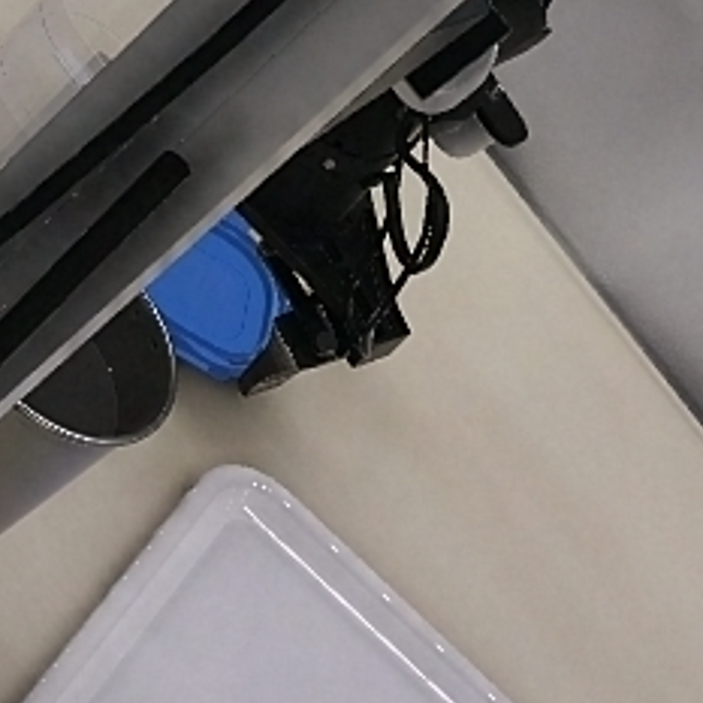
(1) Find which of the spot at pixel 390,339 and the spot at pixel 19,173 lies farther from the camera.
[1] the spot at pixel 19,173 [2] the spot at pixel 390,339
Solution: [2]
(2) Camera distance of the spot at pixel 95,230?
[1] 1.4 feet [2] 2.6 feet [3] 0.8 feet [4] 4.9 feet
Solution: [2]
(3) What's the 3D distance the spot at pixel 19,173 to the spot at pixel 224,698?
[1] 11.6 feet [2] 3.6 feet [3] 2.0 feet [4] 6.5 feet
Solution: [3]
(4) In three-dimensional space, how far apart are the spot at pixel 475,565 and the spot at pixel 390,339?
[1] 2.6 feet [2] 0.5 feet [3] 1.5 feet [4] 0.9 feet
Solution: [2]
